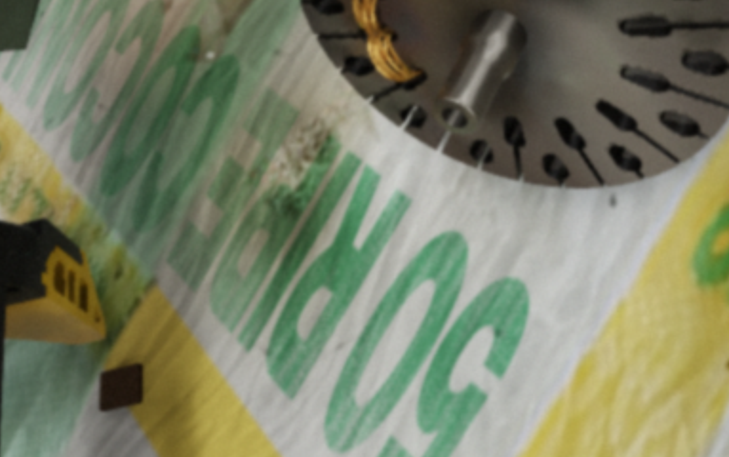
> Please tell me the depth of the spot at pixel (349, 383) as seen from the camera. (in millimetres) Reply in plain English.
About 335 mm from the camera.
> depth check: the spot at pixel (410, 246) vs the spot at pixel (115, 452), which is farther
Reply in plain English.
Probably the spot at pixel (115, 452).
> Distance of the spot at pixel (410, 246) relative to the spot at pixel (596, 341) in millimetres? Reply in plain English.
Straight line: 75 mm.
